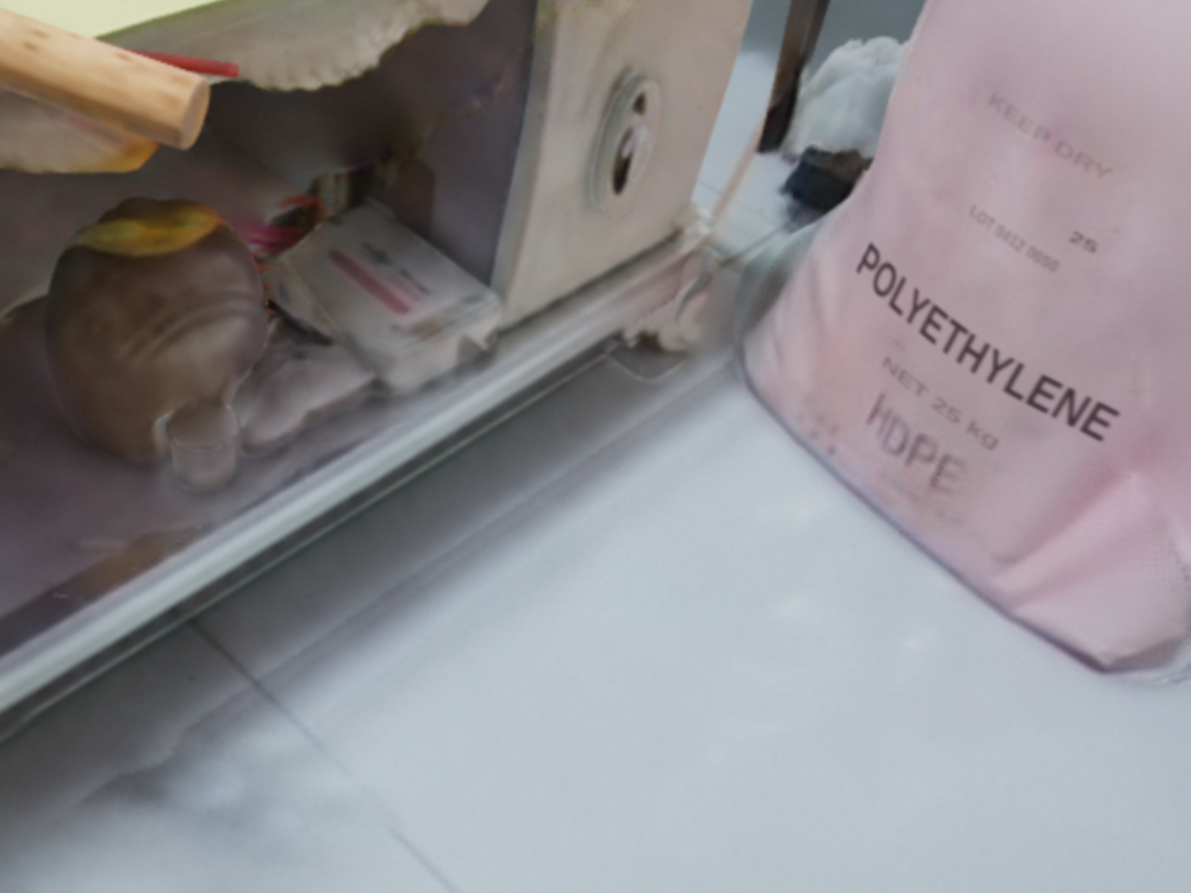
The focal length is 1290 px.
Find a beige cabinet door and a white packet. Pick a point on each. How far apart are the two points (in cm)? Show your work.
Beige cabinet door: at (642, 126), depth ≈ 91.6 cm
White packet: at (358, 266), depth ≈ 95.2 cm
Difference in the image plane ≈ 22.5 cm
Depth difference = 95.2 − 91.6 = 3.6 cm
Distance = √(difference in the image plane² + depth difference²) = √(22.5² + 3.6²) = 22.8 cm
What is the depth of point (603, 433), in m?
1.111
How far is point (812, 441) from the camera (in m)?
1.112
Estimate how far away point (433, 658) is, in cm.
91.6
